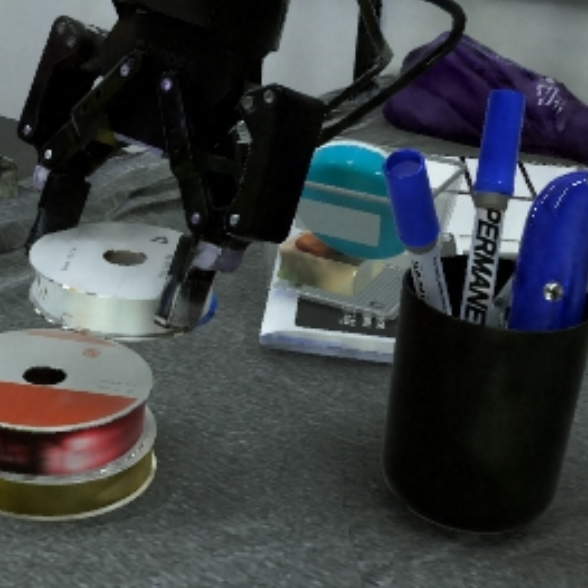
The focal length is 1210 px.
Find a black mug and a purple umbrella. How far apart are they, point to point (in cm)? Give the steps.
Black mug: at (513, 428), depth ≈ 50.0 cm
Purple umbrella: at (553, 112), depth ≈ 108.4 cm
Offset across the image ≈ 29.0 cm
Depth offset = 108.4 - 50.0 = 58.4 cm
Straight-line distance = sqrt(offset across the image^2 + depth offset^2) = sqrt(29.0^2 + 58.4^2) = 65.2 cm
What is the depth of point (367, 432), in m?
0.615
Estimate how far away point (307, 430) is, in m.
0.614
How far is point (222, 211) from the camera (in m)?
0.473
